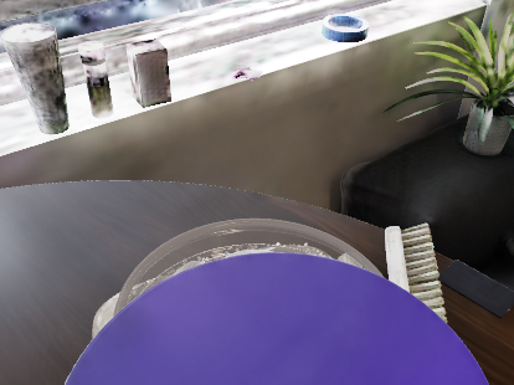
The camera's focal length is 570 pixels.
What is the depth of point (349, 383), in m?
0.120
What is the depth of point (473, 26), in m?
1.155
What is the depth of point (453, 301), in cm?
38.2
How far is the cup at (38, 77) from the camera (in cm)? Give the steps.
True size: about 6.2 cm
Endpoints: (21, 85), (61, 68)
Size in pixels = sqrt((61 - 21)^2 + (85 - 68)^2) = 43 px
Depth = focal length * true size / size in pixels = 570 * 6.2 / 43 = 82.2 cm
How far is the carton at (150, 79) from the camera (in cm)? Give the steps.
True size: about 10.4 cm
Endpoints: (145, 39), (154, 105)
Size in pixels = sqrt((154 - 145)^2 + (105 - 39)^2) = 67 px
Depth = focal length * true size / size in pixels = 570 * 10.4 / 67 = 88.5 cm
